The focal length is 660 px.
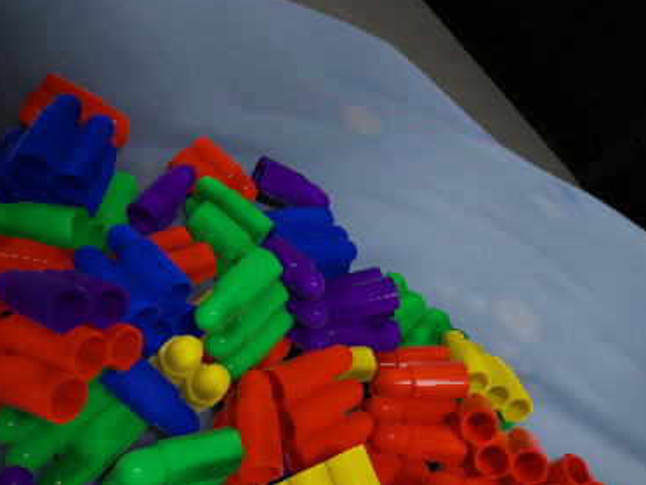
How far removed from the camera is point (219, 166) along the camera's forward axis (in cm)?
32.3

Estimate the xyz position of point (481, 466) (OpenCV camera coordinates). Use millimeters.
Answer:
(64, 91, 267)

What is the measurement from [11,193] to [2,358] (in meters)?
0.079

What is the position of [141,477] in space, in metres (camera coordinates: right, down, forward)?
(-0.054, 0.069, 0.201)

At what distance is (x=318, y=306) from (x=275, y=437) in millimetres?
58

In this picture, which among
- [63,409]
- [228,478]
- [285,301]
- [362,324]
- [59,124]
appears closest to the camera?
[63,409]

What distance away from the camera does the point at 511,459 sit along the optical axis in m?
0.261

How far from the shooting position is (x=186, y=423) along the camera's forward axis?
0.233m

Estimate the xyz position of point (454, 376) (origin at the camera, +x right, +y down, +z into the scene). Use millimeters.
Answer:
(55, 56, 277)

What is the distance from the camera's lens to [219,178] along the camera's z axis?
31.7cm

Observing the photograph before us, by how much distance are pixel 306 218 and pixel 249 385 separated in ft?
0.347

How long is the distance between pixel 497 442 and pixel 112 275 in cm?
16.0

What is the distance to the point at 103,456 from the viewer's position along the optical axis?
0.728ft

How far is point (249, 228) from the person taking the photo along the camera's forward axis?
0.964 ft

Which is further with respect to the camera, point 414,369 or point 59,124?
point 414,369

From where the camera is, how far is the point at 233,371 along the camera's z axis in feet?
0.834

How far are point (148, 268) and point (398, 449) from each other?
12.1 centimetres

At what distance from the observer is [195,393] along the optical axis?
238 millimetres

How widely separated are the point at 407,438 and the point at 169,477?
101mm

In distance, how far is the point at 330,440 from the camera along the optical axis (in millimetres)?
249

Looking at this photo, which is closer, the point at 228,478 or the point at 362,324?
the point at 228,478

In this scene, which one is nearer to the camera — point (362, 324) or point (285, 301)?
point (285, 301)

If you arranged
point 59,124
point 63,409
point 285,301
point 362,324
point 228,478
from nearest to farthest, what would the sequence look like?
point 63,409
point 228,478
point 59,124
point 285,301
point 362,324
